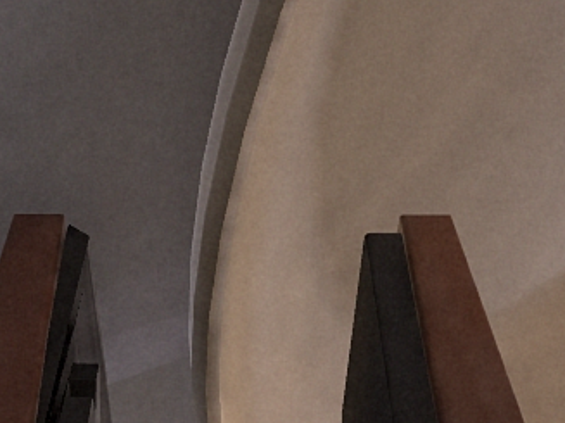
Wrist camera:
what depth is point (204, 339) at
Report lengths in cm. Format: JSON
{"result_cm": 9.9}
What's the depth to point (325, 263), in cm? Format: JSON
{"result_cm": 14.8}
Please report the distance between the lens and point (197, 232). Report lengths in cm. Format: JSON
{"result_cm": 9.8}
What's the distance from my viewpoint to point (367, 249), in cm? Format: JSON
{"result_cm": 9.2}
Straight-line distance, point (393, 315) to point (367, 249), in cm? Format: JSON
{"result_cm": 0.8}
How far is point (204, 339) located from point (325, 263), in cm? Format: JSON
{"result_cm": 5.1}
